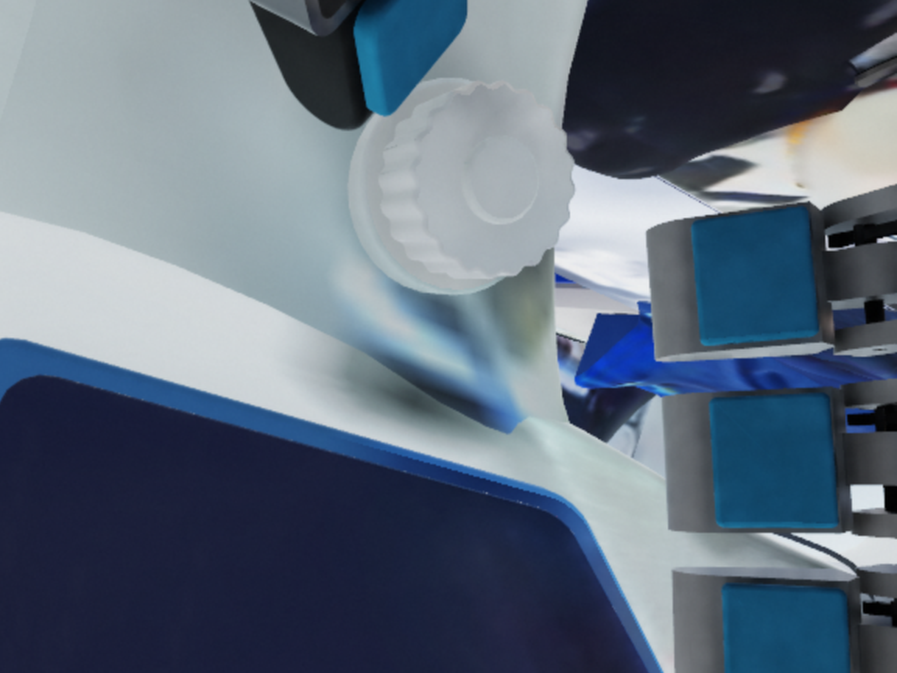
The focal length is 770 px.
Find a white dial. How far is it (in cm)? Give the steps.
Location: (458, 223)
Edge pixels: (347, 186), (574, 186)
Apparent span = 574 − 347 = 227 px
Physical span ≈ 3.9 cm
Distance from the camera = focal length × physical span / apparent span = 770 × 3.9 / 227 = 13.2 cm
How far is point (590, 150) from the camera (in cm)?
28.8
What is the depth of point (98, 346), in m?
0.124
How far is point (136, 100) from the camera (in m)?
0.120
